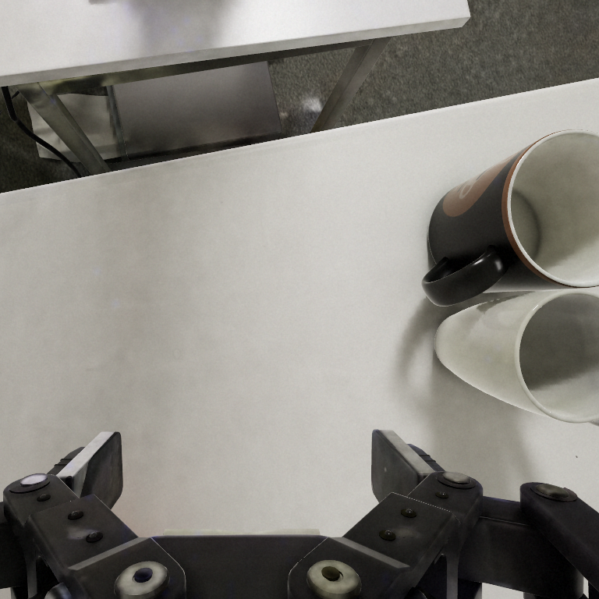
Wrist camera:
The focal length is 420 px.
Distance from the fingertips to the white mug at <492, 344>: 6.2 inches.
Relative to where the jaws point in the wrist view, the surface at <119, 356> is 0.4 inches up.
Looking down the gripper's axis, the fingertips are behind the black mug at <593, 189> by 4.5 inches.
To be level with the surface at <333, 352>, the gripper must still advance 6.1 inches.
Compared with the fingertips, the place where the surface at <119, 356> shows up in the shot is higher.
